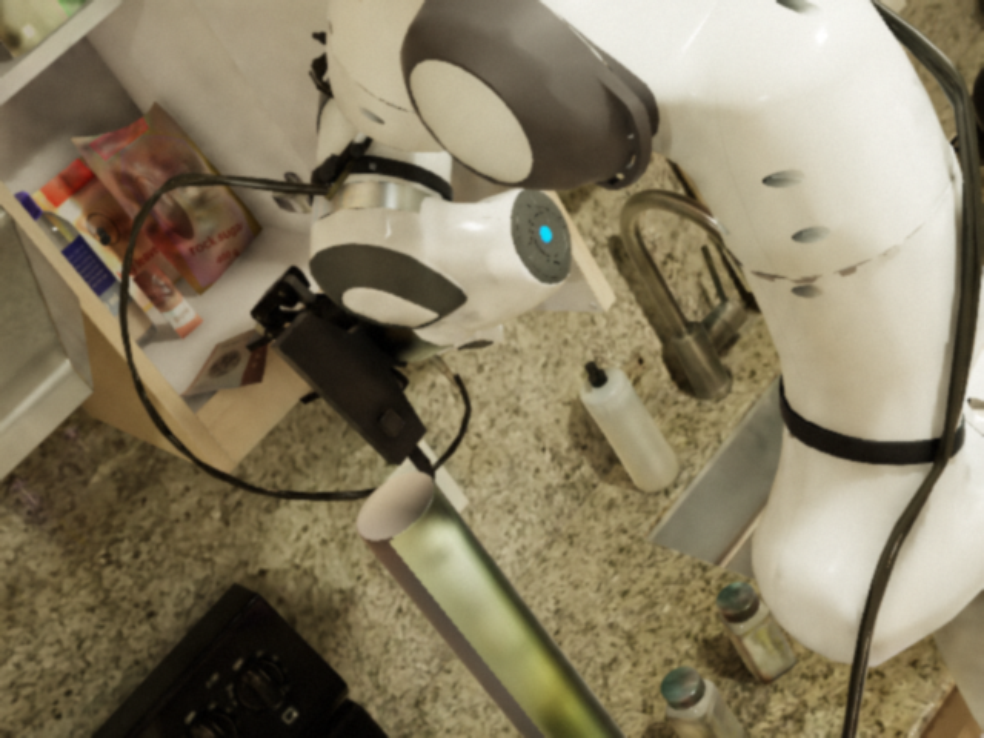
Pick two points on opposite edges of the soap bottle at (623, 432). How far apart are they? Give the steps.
True span ≈ 6.1 cm
Edges: (609, 442), (650, 416)
Span in the image = √((650 - 609)² + (442 - 416)²) = 49 px
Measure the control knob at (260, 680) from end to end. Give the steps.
True span ≈ 5.0 cm
Edges: (260, 661), (260, 708)
Span in the image = 708 - 661 = 47 px
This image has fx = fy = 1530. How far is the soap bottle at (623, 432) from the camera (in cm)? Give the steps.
Depth = focal length × true span / span in the image = 1530 × 6.1 / 49 = 190.5 cm
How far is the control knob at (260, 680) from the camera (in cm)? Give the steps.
Depth = focal length × true span / span in the image = 1530 × 5.0 / 47 = 162.8 cm
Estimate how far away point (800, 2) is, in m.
0.647
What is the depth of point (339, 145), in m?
1.051
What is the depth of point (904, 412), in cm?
72.3
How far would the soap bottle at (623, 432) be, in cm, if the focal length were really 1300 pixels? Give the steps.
Depth = focal length × true span / span in the image = 1300 × 6.1 / 49 = 161.8 cm
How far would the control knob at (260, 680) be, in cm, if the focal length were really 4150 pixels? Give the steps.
Depth = focal length × true span / span in the image = 4150 × 5.0 / 47 = 441.5 cm
